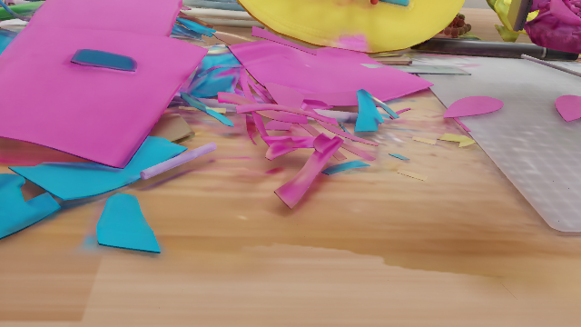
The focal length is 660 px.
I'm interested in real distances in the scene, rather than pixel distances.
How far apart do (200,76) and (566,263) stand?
22.6 centimetres

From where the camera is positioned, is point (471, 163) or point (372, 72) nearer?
point (471, 163)

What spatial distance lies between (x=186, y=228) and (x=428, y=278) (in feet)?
0.325

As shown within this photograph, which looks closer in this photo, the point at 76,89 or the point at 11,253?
the point at 11,253

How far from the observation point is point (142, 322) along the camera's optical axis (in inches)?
8.46

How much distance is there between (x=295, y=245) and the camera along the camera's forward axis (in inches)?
10.43

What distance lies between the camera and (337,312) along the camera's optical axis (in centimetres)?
22.7

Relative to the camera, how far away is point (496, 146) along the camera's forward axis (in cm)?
37.4

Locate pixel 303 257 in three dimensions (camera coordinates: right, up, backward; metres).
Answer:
(0.005, -0.037, -0.257)

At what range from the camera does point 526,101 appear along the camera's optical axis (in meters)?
0.458

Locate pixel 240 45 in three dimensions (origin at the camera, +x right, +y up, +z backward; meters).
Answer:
(-0.034, 0.079, -0.442)

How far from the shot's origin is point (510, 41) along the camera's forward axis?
0.602 m

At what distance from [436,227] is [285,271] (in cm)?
7.7

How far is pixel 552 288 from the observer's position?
250mm

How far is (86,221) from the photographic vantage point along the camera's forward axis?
27.1cm

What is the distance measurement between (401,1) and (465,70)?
3.02 inches

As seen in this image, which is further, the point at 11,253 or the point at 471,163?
the point at 471,163
